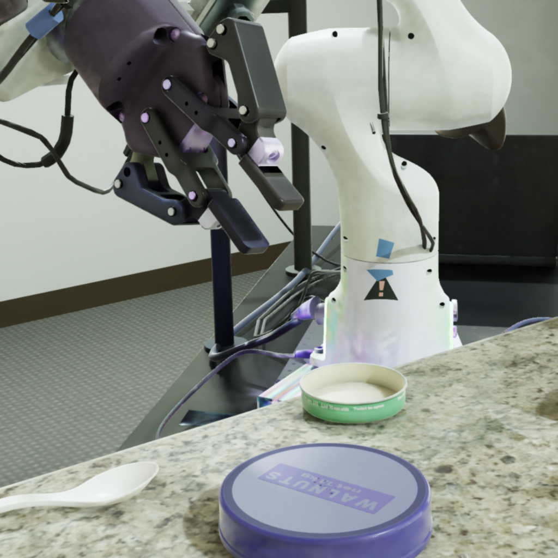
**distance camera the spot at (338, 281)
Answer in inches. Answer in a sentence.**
From where the picture was taken, the spot at (338, 281) is about 72.1in away.

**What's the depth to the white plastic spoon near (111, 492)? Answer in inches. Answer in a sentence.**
In camera coordinates, the white plastic spoon near (111, 492) has a depth of 24.4in.

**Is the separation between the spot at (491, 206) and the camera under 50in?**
nope

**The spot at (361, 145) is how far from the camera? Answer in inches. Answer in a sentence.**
The distance from the camera to the spot at (361, 145) comes out to 44.7in.

